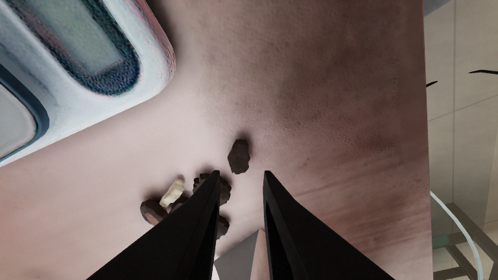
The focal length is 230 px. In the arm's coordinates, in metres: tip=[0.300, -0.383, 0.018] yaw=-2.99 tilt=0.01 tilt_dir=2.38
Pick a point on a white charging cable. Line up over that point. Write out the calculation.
White charging cable: pixel (466, 234)
Going straight down, the gripper lands at: (241, 159)
Offset right in the picture ≈ 0.297 m
Offset up in the picture ≈ -0.176 m
Picture right, in the arm's axes = (cos(yaw), sin(yaw)) = (cos(-2.99), sin(-2.99)) = (-0.989, -0.151)
Picture up, in the arm's axes = (-sin(yaw), cos(yaw)) = (0.151, -0.989)
Move = offset right × picture right + offset up × picture up = 0.297 × (-0.989, -0.151) + (-0.176) × (0.151, -0.989) = (-0.320, 0.129) m
New position = tip + move = (0.300, -0.383) + (-0.320, 0.129) = (-0.020, -0.254) m
Distance to move = √((-0.320)² + 0.129²) = 0.345 m
Already lined up (within 0.02 m)? 0.345 ≥ 0.02, so no
